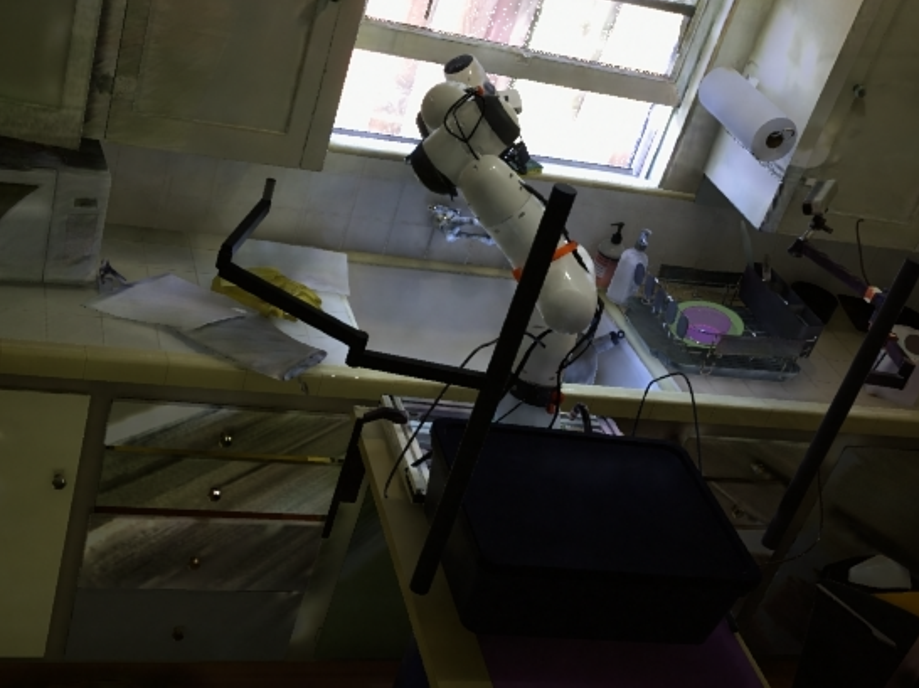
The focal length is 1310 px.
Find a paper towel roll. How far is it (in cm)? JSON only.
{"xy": [748, 101], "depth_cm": 295.9}
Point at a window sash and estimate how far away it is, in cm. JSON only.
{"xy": [409, 39], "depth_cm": 300.2}
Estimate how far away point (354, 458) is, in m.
2.559
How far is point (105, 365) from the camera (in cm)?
253.1
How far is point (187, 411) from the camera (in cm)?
264.2
